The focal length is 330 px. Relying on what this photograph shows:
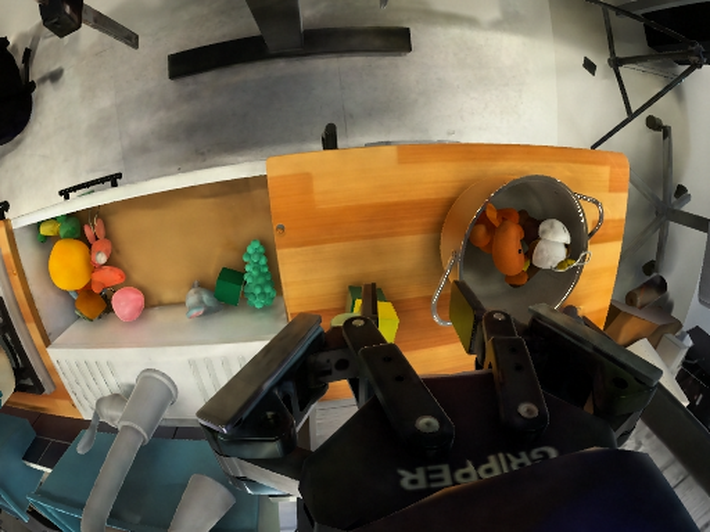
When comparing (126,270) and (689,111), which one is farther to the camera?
(689,111)

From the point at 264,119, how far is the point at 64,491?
2.644 feet

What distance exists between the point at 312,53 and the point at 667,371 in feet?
4.881

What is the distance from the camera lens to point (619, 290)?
1.083 meters

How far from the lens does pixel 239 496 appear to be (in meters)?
0.209

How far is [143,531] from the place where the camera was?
157 mm

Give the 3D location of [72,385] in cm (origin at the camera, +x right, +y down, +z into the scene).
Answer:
(-36.1, 15.3, 29.3)

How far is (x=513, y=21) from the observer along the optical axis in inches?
27.35

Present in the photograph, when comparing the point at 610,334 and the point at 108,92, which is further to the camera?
the point at 610,334

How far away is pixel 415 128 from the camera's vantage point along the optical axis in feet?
2.583

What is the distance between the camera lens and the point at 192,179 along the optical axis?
9.83 inches

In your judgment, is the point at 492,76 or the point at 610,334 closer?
the point at 492,76

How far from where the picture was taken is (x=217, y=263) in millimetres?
366

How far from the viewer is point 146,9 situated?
568 mm

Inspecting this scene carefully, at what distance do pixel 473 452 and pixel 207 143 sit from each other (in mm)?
857

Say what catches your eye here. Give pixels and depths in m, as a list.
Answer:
- orange plush toy (501,241): 0.223 m
- pink ball shaped toy (128,302): 0.323 m
- green block (223,287): 0.347 m
- green toy grapes (255,276): 0.349 m
- tap spout (125,449): 0.205 m

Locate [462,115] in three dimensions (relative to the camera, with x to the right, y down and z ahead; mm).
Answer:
(287, -401, 787)

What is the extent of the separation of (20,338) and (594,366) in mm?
515
